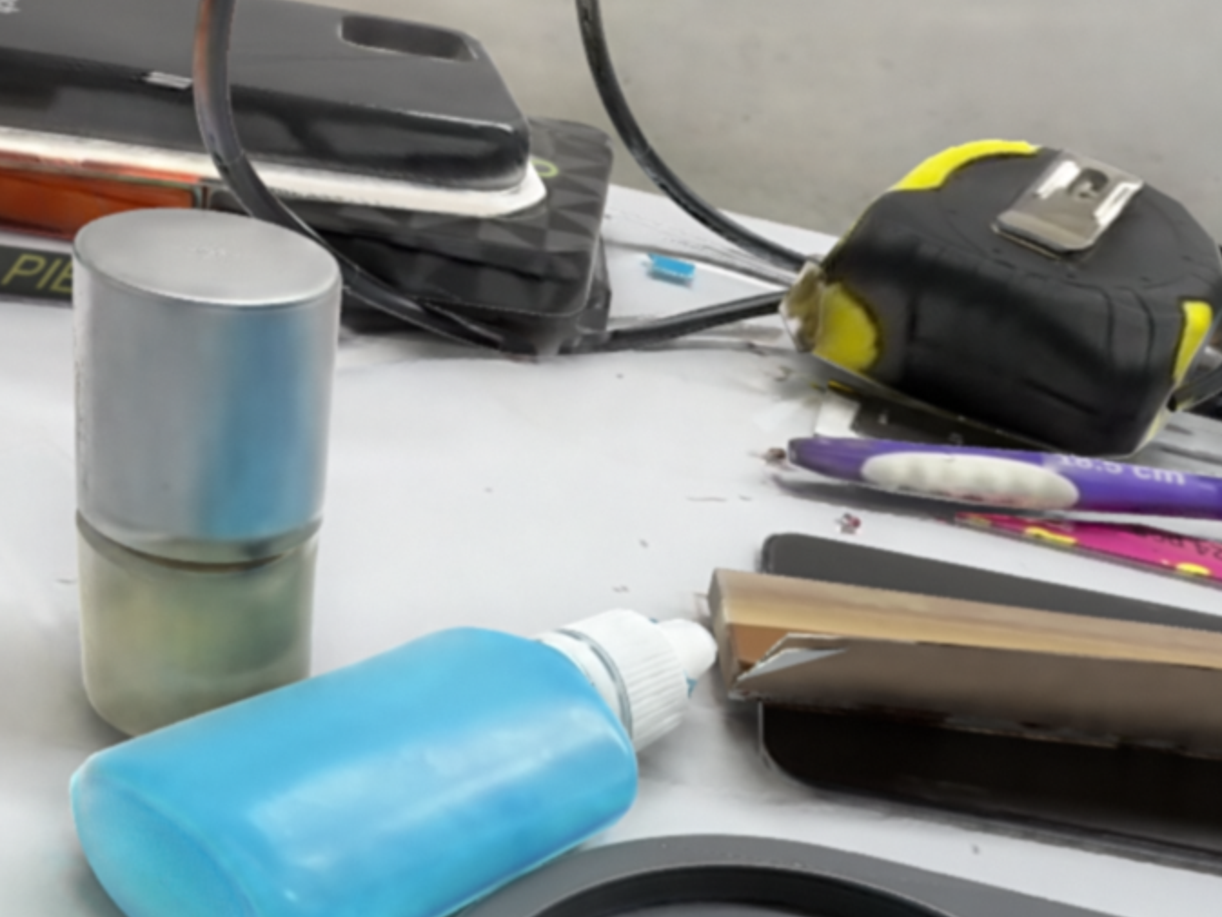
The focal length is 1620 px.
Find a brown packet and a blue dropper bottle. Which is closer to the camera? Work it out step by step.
Brown packet: at (834, 621), depth ≈ 23.4 cm
Blue dropper bottle: at (485, 765), depth ≈ 17.1 cm
Comparison: 17.1 < 23.4
Closer: blue dropper bottle
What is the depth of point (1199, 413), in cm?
32.2
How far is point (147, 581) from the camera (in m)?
0.18
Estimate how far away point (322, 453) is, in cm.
18.3
